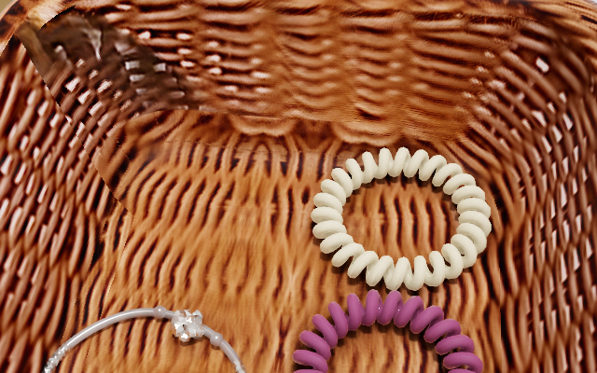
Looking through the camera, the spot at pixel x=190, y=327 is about 20.0 cm away.
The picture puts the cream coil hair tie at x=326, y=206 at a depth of 23.1 cm.
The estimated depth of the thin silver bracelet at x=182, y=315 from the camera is 20.1 cm.
